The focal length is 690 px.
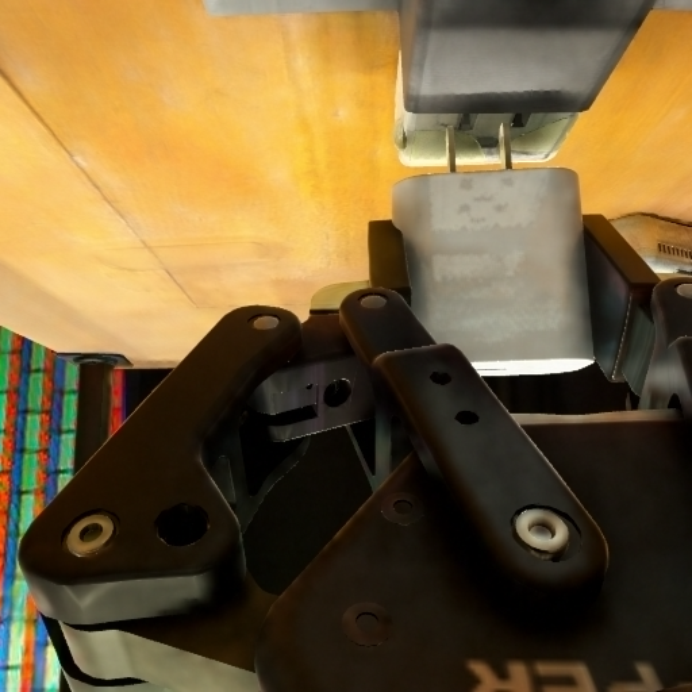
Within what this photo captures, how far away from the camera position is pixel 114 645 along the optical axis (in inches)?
3.00

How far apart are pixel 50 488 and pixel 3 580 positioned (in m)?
0.105

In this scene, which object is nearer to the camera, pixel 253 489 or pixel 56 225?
pixel 253 489

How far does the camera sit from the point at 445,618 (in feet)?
0.223

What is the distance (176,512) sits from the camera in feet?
0.261

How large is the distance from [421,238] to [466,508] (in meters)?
0.083

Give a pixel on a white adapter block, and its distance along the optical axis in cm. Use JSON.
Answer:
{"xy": [504, 235], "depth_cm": 14.4}

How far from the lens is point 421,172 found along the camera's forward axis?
0.838ft

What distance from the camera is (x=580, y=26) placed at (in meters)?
0.130

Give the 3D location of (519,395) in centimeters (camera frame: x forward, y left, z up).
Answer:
(69.8, -17.7, -5.0)

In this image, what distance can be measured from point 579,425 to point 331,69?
13.6 cm

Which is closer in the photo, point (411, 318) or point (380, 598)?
point (380, 598)

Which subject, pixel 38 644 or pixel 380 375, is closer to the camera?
pixel 380 375

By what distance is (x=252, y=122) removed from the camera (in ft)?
0.714

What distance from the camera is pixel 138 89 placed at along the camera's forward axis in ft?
0.651

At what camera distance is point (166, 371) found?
690 millimetres

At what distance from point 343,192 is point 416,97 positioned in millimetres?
119

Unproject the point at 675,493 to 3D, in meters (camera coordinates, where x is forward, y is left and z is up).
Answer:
(0.082, -0.039, -0.018)
